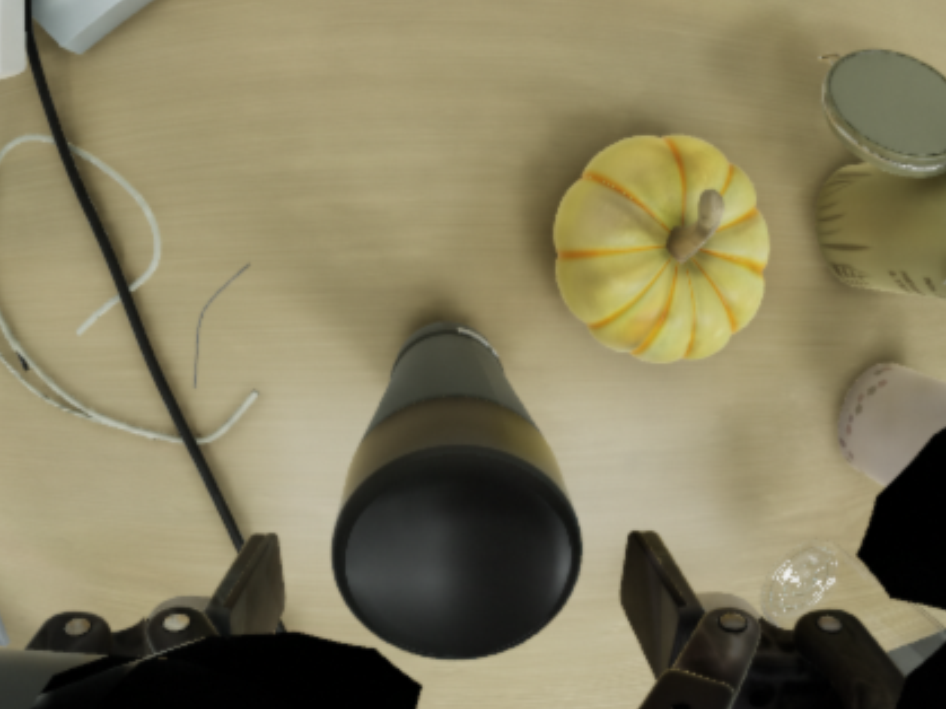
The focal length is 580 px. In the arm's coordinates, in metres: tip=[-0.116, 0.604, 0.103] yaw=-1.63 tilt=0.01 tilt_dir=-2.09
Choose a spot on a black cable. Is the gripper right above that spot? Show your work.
Black cable: at (62, 147)
Spot straight below the gripper: (450, 495)
Offset right in the image ≈ -0.257 m
Offset up in the image ≈ 0.153 m
Image right, in the arm's axes = (cos(yaw), sin(yaw)) = (cos(-1.63), sin(-1.63)) = (-0.059, -0.998)
Image up, in the arm's axes = (-sin(yaw), cos(yaw)) = (0.998, -0.059)
Move = offset right × image right + offset up × image up = -0.257 × (-0.059, -0.998) + 0.153 × (0.998, -0.059) = (0.168, 0.247) m
Goal = tip + move = (-0.116, 0.604) + (0.168, 0.247) = (0.052, 0.851) m
Length of the move = √(0.168² + 0.247²) = 0.299 m
Lined up (within 0.02 m)? 0.299 ≥ 0.02, so no
